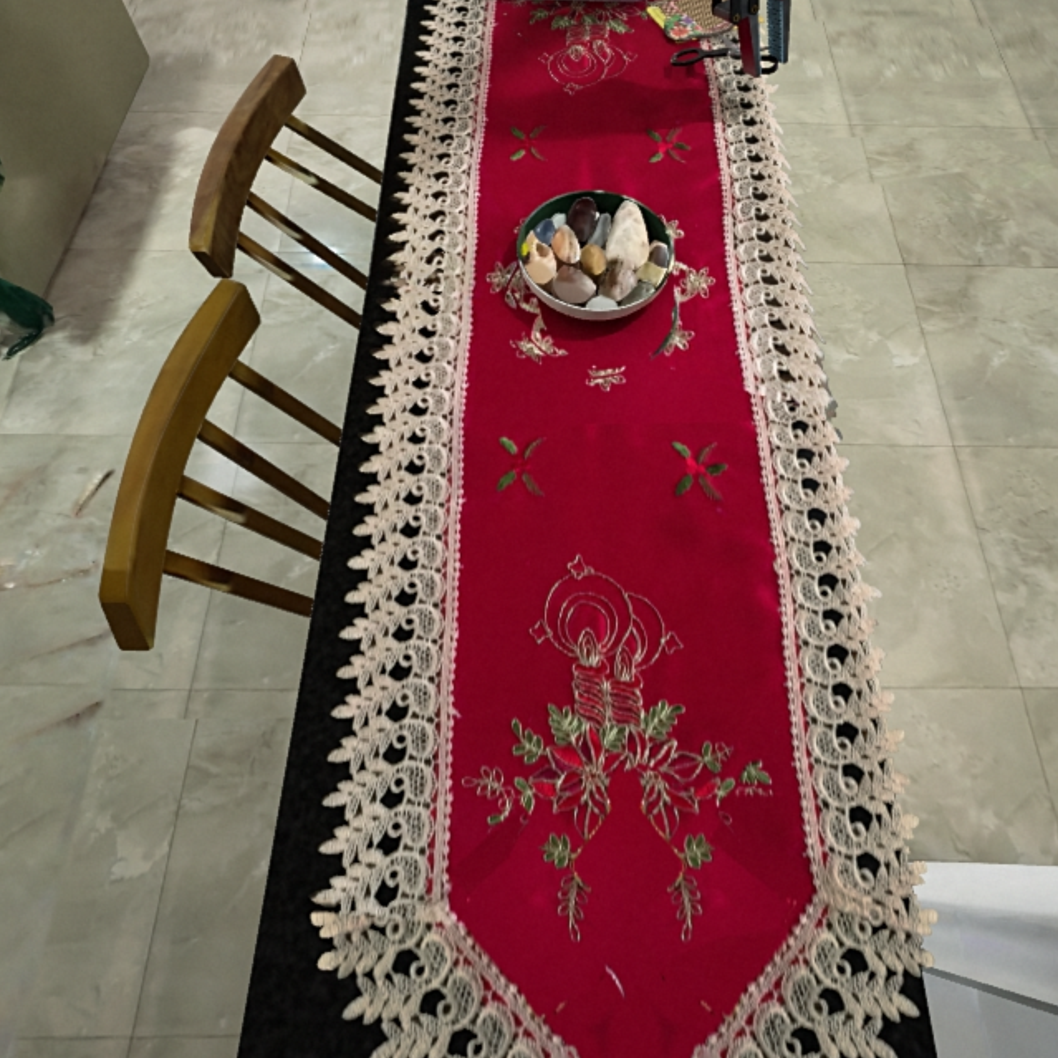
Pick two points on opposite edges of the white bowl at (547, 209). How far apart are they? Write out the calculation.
Real size ≈ 14.4 cm
Edge pixels: (516, 254), (673, 254)
Size in pixels = 673 − 516 = 157 px
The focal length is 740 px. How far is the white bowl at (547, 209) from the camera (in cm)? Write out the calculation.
Depth = focal length × real size ÷ size in pixels = 740 × 14.4 ÷ 157 = 67.9 cm
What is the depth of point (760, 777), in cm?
50.2
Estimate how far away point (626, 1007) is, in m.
0.442
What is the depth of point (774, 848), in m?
0.483
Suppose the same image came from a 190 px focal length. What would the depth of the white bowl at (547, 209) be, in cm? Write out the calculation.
Depth = focal length × real size ÷ size in pixels = 190 × 14.4 ÷ 157 = 17.4 cm
